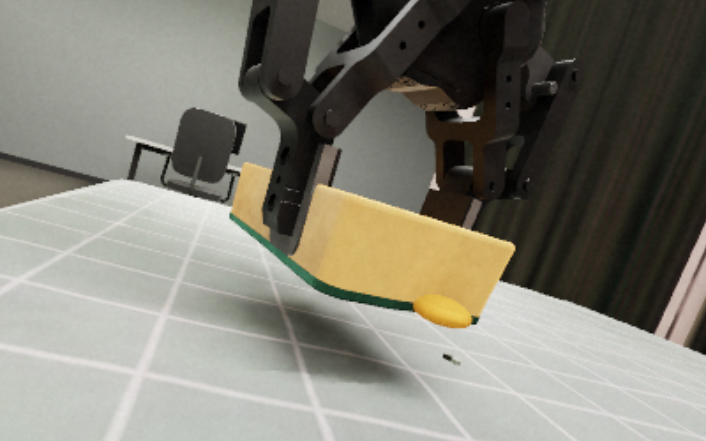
Question: How much more depth does the point at (x=560, y=286) have than the point at (x=378, y=413), in centimetres? Digits only.
Answer: 76.2

Question: How much more depth does the point at (x=687, y=87) have than the point at (x=69, y=399), in centimetres? Digits only.
Answer: 76.2

Question: How much more depth does the point at (x=574, y=16) have than the point at (x=9, y=309), in centimetres? Digits only.
Answer: 79.9

Question: What is the true 3D distance from the point at (x=574, y=16) to the point at (x=560, y=286), in centimetres? Digits only.
Answer: 54.1

Question: Please give distance of the point at (x=362, y=253) from the point at (x=687, y=87). (Unit: centimetres) Digits only.
Answer: 94.9

Question: Tell me the distance from the viewpoint to the point at (x=362, y=253). (Unit: centimetres) Digits only.
Answer: 11.0

